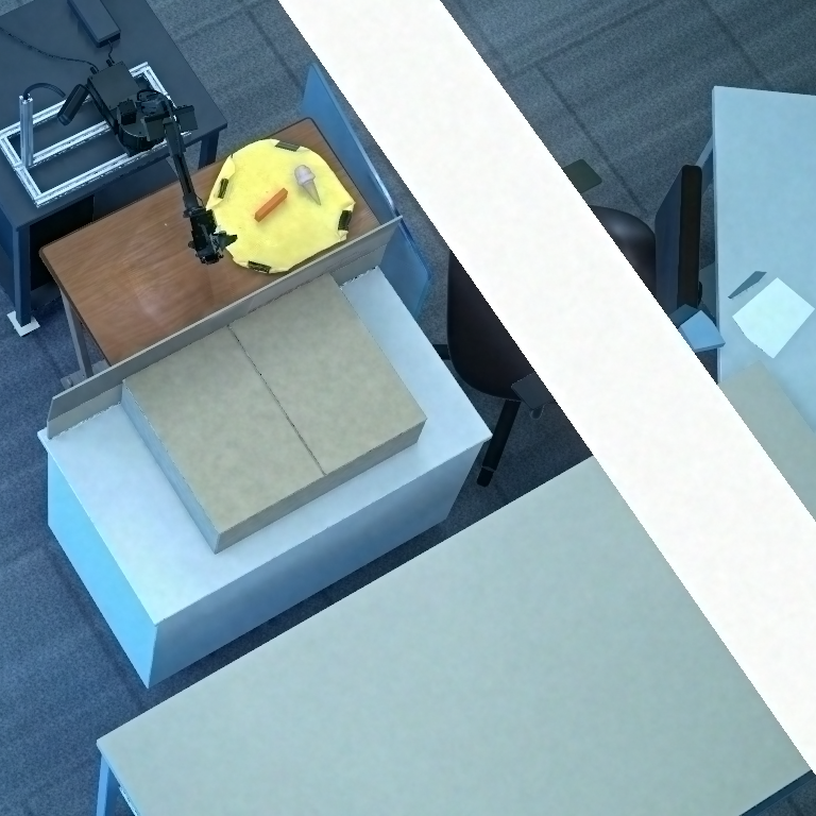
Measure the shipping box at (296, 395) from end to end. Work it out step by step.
Real size ≈ 51.8 cm
Endpoints: (162, 470), (381, 349)
Size in pixels = √((381 − 162)² + (470 − 349)²) = 250 px
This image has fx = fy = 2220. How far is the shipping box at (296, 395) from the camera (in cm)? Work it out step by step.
Depth = focal length × real size / size in pixels = 2220 × 51.8 / 250 = 460.0 cm
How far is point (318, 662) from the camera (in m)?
4.308
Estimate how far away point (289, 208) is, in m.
4.716
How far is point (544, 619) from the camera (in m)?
4.383
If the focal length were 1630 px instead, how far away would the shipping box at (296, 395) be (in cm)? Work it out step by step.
Depth = focal length × real size / size in pixels = 1630 × 51.8 / 250 = 337.7 cm
